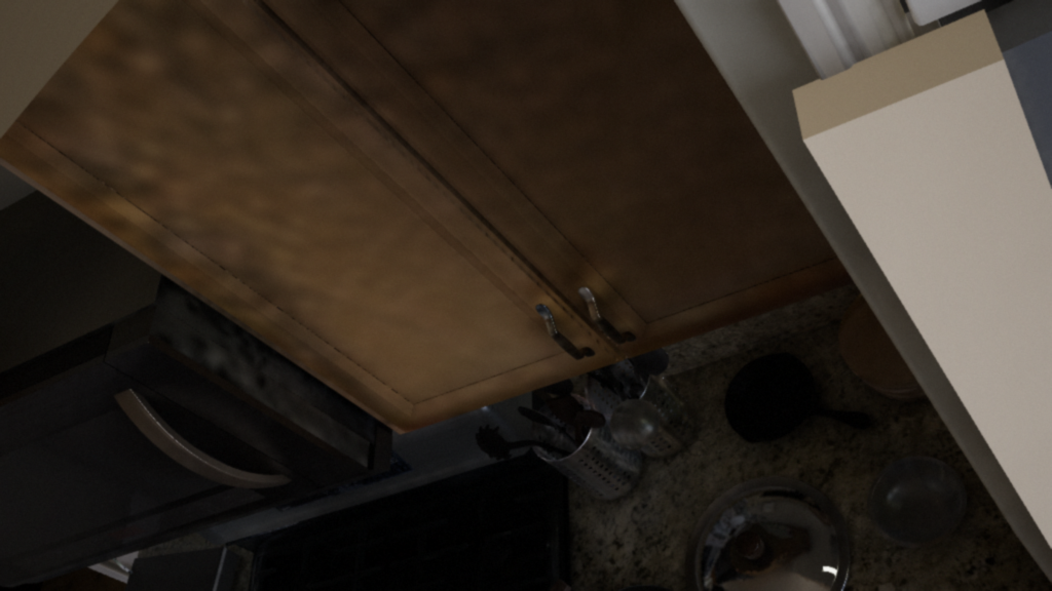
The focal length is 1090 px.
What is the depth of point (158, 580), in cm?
235.2
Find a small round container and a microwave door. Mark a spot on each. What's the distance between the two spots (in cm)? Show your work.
Small round container: pixel (918, 489), depth ~ 159.2 cm
Microwave door: pixel (76, 503), depth ~ 153.6 cm
Difference in the image plane ~ 121.2 cm
Depth difference = 159.2 - 153.6 = 5.6 cm
Straight-line distance = sqrt(difference in the image plane**2 + depth difference**2) = sqrt(121.2**2 + 5.6**2) = 121.3 cm
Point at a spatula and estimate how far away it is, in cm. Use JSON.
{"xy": [567, 411], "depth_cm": 177.3}
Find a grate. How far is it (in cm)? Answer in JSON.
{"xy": [556, 495], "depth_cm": 192.4}
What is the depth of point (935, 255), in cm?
63.4
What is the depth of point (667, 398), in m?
1.79
